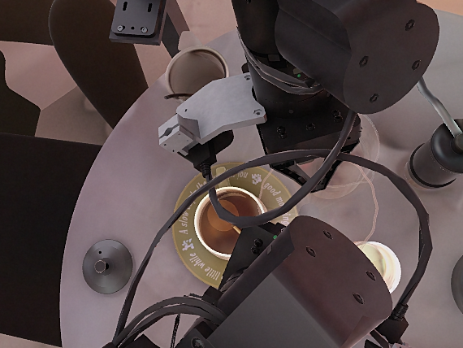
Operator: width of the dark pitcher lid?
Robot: Roughly 7 cm
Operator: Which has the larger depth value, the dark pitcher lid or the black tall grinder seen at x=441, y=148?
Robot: The dark pitcher lid
